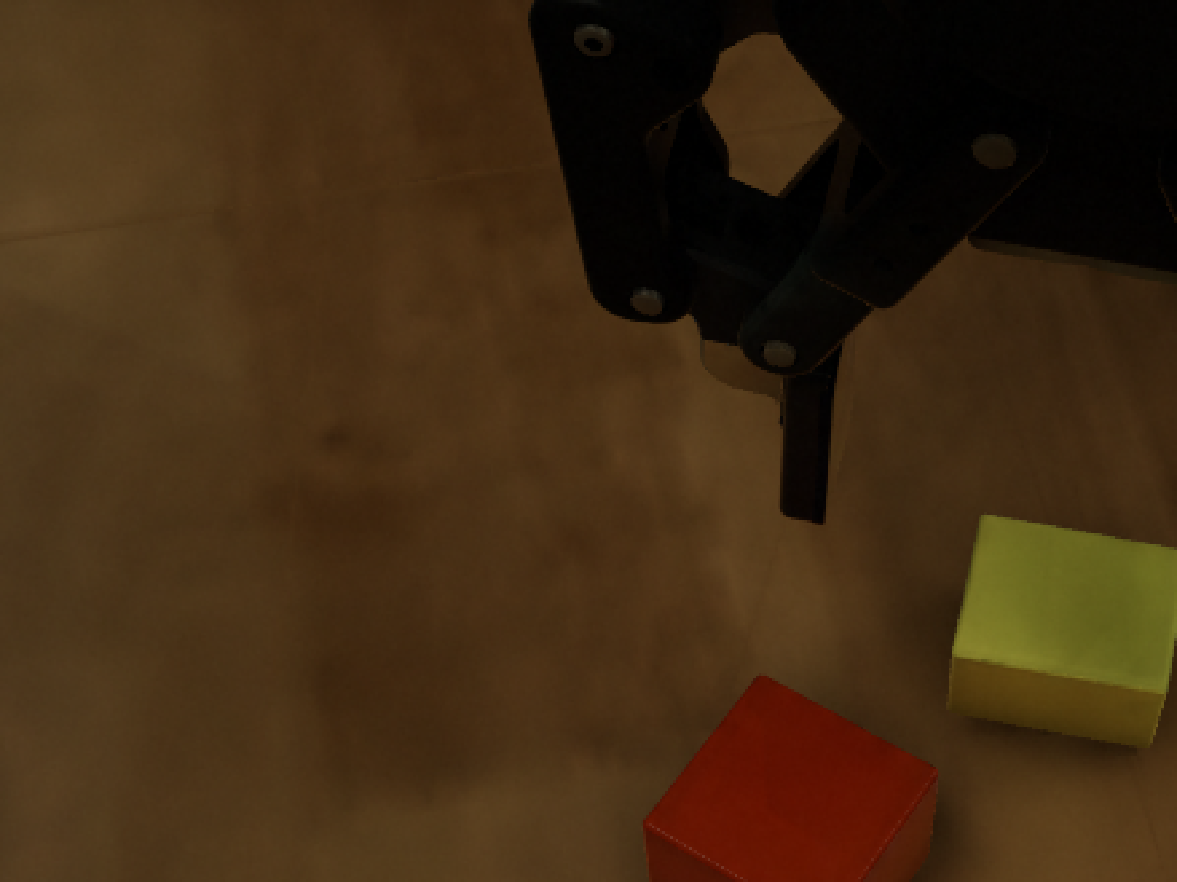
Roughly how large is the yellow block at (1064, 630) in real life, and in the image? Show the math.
Real span: about 3.4 cm
Opposite edges: (960, 612), (1173, 650)
Span in pixels = sqrt((1173 - 960)^2 + (650 - 612)^2) = 216 px
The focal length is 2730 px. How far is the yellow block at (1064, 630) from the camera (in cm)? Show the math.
Depth = focal length * real span / span in pixels = 2730 * 3.4 / 216 = 43.0 cm
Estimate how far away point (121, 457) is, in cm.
46.8
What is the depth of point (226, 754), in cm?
43.7
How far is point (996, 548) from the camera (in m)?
0.434
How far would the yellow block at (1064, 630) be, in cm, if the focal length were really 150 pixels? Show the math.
Depth = focal length * real span / span in pixels = 150 * 3.4 / 216 = 2.4 cm
